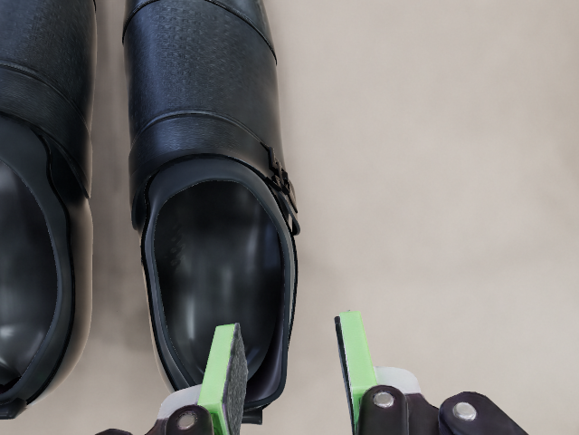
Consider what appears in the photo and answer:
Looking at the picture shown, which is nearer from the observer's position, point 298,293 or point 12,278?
point 12,278

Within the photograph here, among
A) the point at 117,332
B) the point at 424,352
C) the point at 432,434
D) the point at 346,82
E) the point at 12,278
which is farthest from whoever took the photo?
the point at 424,352

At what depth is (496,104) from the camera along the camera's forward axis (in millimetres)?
325

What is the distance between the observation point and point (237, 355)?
144mm

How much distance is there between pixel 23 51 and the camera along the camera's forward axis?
0.180m

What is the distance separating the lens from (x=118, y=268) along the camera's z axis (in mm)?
266

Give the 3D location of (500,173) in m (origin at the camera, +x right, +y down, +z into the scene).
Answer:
(0.160, -0.033, 0.331)

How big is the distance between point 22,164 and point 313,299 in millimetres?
196

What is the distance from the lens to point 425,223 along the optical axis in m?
0.318

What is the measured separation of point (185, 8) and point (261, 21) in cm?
4.5

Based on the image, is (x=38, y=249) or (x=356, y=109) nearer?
(x=38, y=249)

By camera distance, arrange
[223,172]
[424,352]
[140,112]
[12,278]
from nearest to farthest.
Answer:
[223,172], [140,112], [12,278], [424,352]

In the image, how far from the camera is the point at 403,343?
0.323 m

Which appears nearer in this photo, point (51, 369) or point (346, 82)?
point (51, 369)

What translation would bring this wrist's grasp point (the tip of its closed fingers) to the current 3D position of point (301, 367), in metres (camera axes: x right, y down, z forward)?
(0.008, 0.059, 0.144)

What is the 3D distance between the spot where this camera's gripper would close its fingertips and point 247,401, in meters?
0.090

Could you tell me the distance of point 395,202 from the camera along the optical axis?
0.311 meters

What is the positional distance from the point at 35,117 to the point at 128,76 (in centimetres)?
6.1

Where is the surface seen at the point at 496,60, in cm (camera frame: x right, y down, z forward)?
(15.2, -11.5, 32.1)

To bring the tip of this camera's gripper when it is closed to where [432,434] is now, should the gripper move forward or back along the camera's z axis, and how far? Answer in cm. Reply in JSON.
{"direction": "back", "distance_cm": 5.2}

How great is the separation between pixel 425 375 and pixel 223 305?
17.6 centimetres

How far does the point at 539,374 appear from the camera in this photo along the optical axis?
1.176ft

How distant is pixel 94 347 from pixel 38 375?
9.7 centimetres

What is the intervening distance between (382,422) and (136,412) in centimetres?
22.2

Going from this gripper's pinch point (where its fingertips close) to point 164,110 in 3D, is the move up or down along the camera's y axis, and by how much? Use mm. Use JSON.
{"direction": "up", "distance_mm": 91}

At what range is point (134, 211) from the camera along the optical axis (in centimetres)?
19.6

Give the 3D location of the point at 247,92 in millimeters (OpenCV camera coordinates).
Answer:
(-21, -62, 220)
